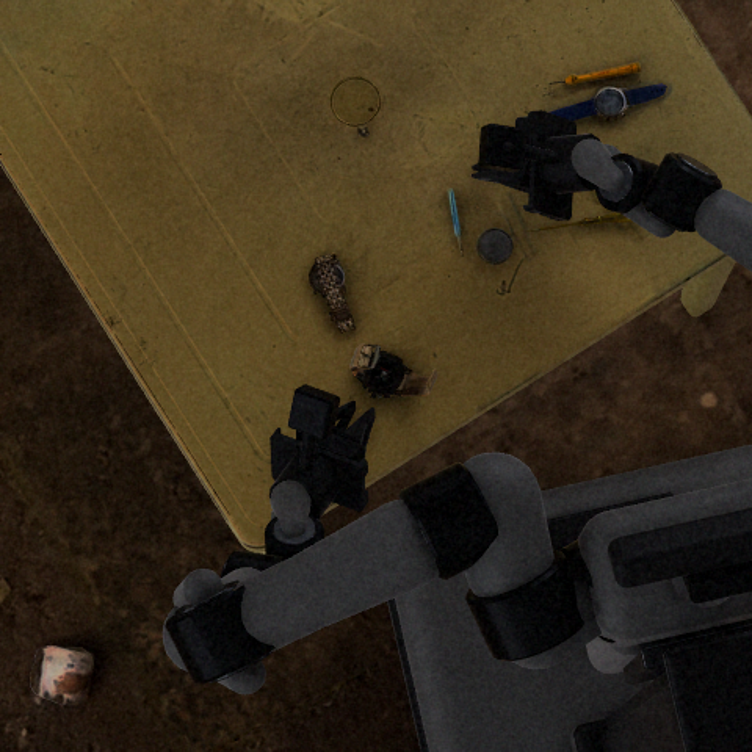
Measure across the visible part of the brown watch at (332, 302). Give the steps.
True span ≈ 8.2 cm
Endpoints: (321, 255), (340, 333)
Apparent span = √((340 - 321)² + (333 - 255)²) = 80 px
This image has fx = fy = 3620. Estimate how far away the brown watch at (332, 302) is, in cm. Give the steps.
Distance = focal length · true span / apparent span = 3620 · 8.2 / 80 = 371.0 cm
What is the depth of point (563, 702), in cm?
414.2
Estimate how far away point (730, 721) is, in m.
3.120
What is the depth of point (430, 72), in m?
3.728
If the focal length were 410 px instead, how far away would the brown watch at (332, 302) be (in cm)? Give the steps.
Distance = focal length · true span / apparent span = 410 · 8.2 / 80 = 42.0 cm
